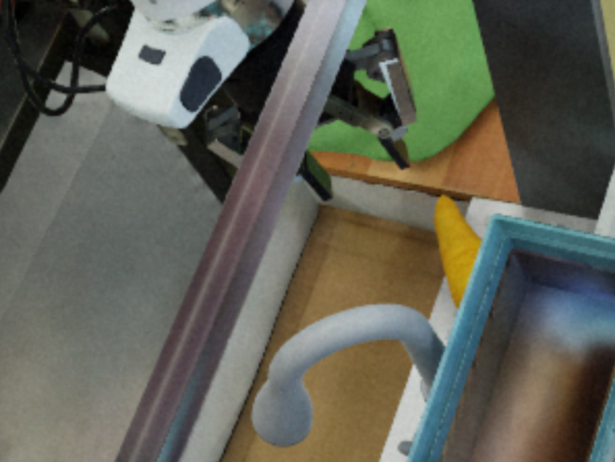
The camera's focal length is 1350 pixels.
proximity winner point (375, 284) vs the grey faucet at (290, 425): grey faucet at (290, 425)
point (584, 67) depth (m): 0.784
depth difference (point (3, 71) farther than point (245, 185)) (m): 0.548
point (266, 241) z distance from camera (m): 0.462
